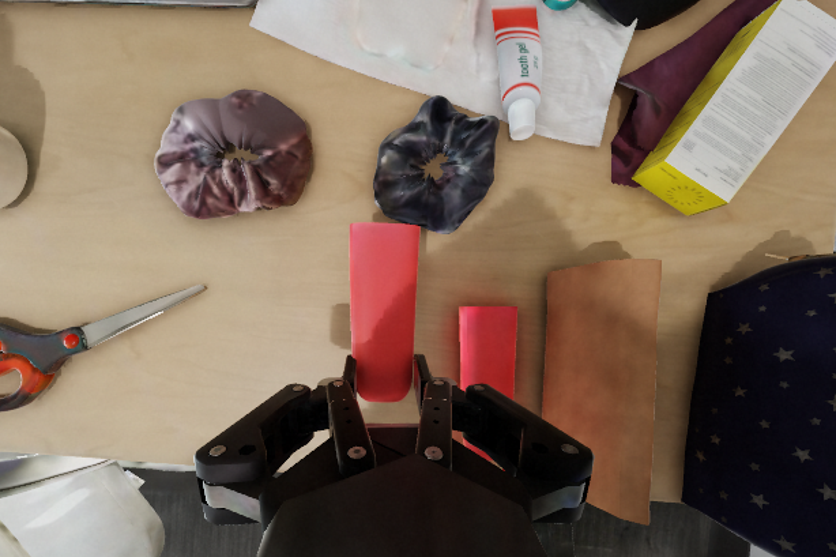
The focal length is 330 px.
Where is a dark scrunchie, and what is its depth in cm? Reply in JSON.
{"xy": [403, 187], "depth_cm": 24.0}
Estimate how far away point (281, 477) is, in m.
0.10
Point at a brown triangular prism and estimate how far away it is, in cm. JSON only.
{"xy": [580, 337], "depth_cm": 22.7}
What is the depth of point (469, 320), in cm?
23.7
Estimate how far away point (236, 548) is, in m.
1.03
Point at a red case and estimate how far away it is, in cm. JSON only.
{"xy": [386, 343], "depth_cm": 19.3}
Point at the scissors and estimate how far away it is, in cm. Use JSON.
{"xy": [23, 349], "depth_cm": 24.6}
